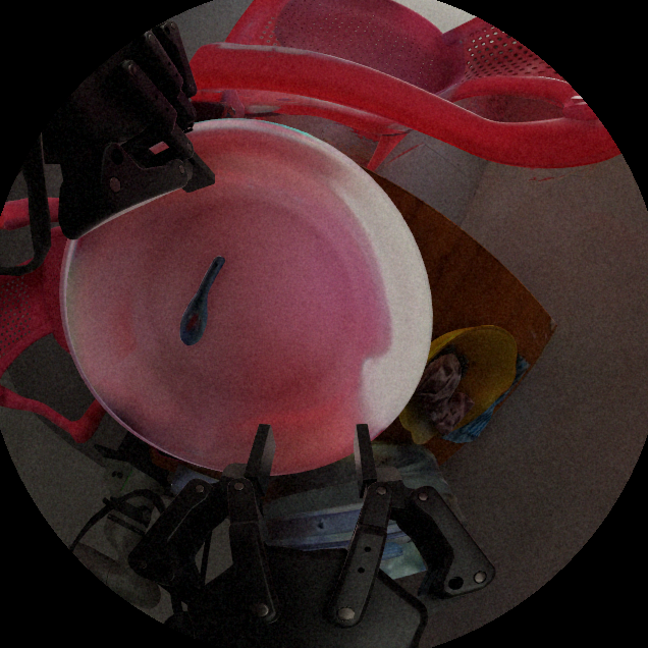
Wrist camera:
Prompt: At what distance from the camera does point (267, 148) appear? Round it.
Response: 10 cm

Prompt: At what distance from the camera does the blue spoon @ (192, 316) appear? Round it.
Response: 24 cm

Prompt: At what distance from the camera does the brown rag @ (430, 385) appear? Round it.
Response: 25 cm

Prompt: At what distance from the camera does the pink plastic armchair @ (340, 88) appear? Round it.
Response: 11 cm

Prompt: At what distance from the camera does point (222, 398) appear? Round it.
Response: 29 cm

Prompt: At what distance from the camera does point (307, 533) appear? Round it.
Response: 19 cm

